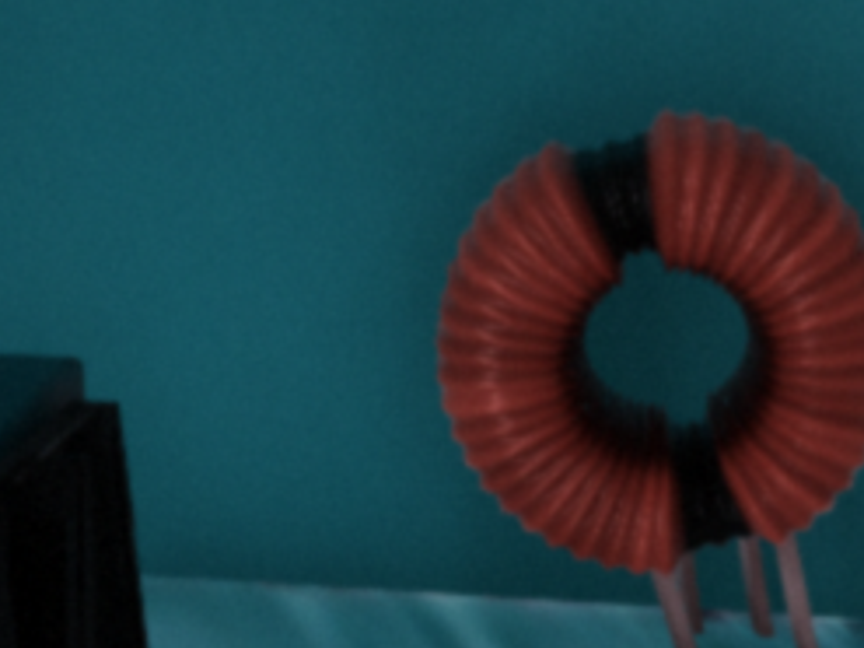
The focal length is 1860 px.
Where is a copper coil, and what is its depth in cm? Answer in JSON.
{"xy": [498, 352], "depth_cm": 10.6}
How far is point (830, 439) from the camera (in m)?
0.108
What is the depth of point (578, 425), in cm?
10.8
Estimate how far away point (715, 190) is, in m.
0.104
